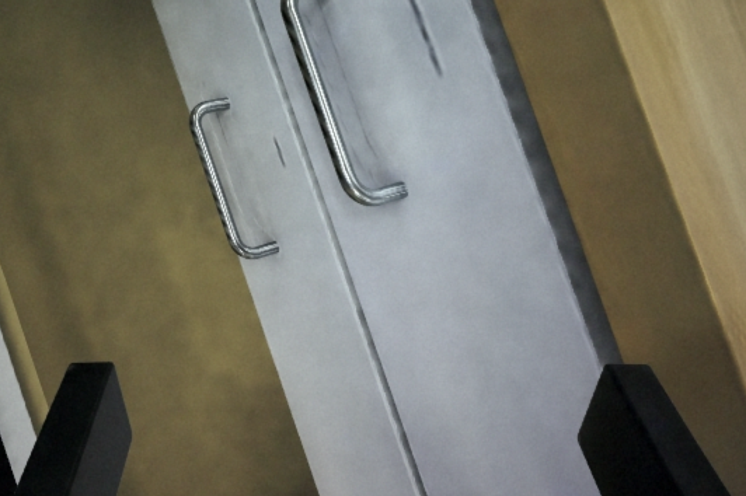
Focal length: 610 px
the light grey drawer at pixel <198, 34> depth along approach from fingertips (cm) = 34
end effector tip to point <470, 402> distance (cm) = 18
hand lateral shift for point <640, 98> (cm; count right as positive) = 9
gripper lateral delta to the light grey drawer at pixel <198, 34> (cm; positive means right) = -8
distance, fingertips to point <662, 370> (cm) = 13
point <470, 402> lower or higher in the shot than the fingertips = lower
